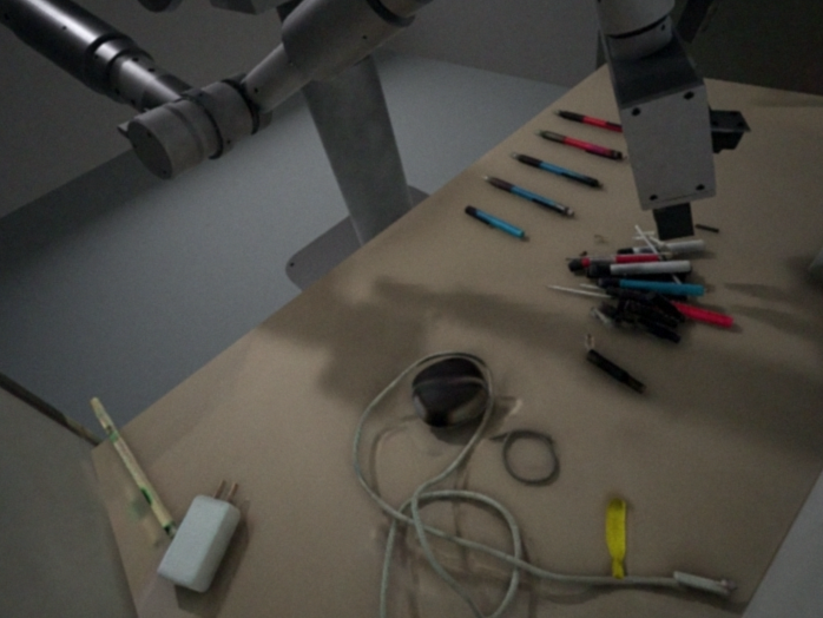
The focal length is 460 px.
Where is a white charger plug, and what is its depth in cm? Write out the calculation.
Position in the image: (193, 545)
Edge pixels: (182, 522), (227, 545)
Span in pixels = √((227 − 182)² + (545 − 522)²) = 51 px
Physical span ≈ 4.0 cm
Depth = focal length × physical span ÷ span in pixels = 460 × 4.0 ÷ 51 = 36.1 cm
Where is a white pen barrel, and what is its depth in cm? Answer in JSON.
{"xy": [652, 268], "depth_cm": 43.7}
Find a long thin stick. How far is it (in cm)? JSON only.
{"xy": [104, 420], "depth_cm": 48.1}
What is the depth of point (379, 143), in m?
0.951
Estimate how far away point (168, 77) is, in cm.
43.9
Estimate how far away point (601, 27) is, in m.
0.304
